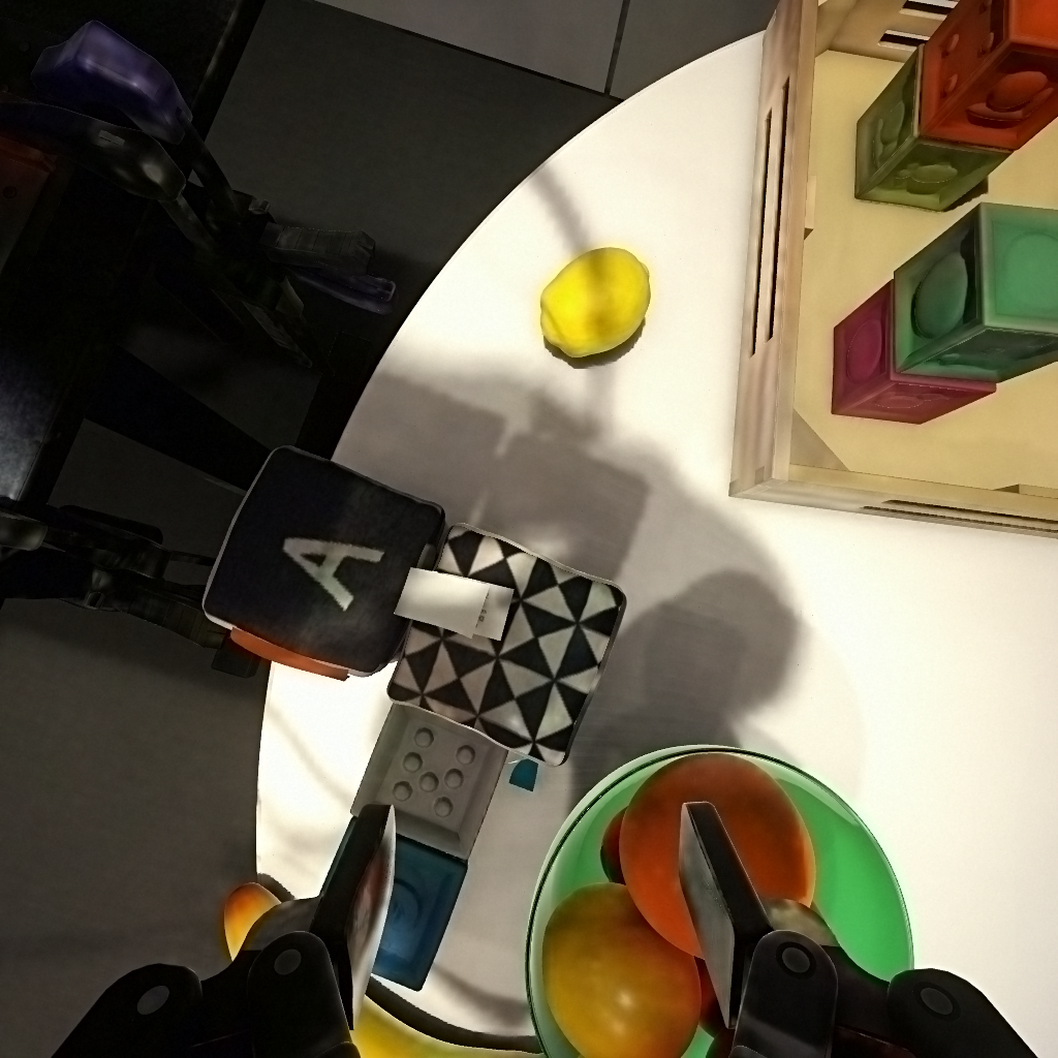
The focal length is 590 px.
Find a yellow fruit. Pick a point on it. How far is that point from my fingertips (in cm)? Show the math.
Where the fingertips would meet: at (539, 816), depth ≈ 14.8 cm
Yellow fruit: at (570, 305), depth ≈ 29.2 cm
Forward = object depth − fingertip depth = 29.2 − 14.8 = 14.4 cm
Right of the fingertips ≈ 1.8 cm
Down from the fingertips ≈ -18.4 cm
Straight-line distance = √(forward² + right² + down²) = √(14.4² + 1.8² + (-18.4)²) = 23.4 cm
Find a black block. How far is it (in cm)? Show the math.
Location: (358, 585)
Edge pixels: (228, 531), (498, 640)
Span in the image = √((498 − 228)² + (640 − 531)²) = 291 px
Actual span ≈ 11.8 cm
Depth = focal length × actual span / span in the image = 590 × 11.8 / 291 = 23.9 cm
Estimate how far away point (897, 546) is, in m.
0.337
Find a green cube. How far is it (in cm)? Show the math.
Location: (944, 314)
Edge pixels: (975, 205), (975, 381)
Span in the image = 381 − 205 = 176 px
Actual span ≈ 8.0 cm
Depth = focal length × actual span / span in the image = 590 × 8.0 / 176 = 26.8 cm
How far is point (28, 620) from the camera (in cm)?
100.0
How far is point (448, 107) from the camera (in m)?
1.154
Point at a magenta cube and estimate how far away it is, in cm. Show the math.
Location: (870, 344)
Edge pixels: (839, 322), (934, 419)
Span in the image = √((934 − 839)² + (419 − 322)²) = 136 px
Actual span ≈ 7.5 cm
Depth = focal length × actual span / span in the image = 590 × 7.5 / 136 = 32.5 cm
